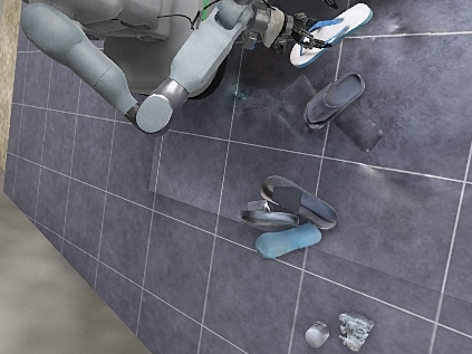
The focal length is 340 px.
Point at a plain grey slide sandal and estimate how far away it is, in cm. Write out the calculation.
Position in the image: (338, 97)
Edges: (304, 122), (360, 76)
Apparent span = √((360 − 304)² + (122 − 76)²) = 72 px
True span ≈ 23.3 cm
Depth = focal length × true span / apparent span = 340 × 23.3 / 72 = 110.0 cm
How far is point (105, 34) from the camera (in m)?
1.387
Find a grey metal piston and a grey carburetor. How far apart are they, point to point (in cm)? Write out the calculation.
Grey metal piston: at (319, 336), depth ≈ 110.0 cm
Grey carburetor: at (359, 324), depth ≈ 104.9 cm
Gap in the image plane ≈ 12.8 cm
Depth gap = 110.0 − 104.9 = 5.1 cm
Total distance = √(gap in the image plane² + depth gap²) = √(12.8² + 5.1²) = 13.8 cm
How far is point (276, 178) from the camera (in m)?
1.180
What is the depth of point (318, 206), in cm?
113.5
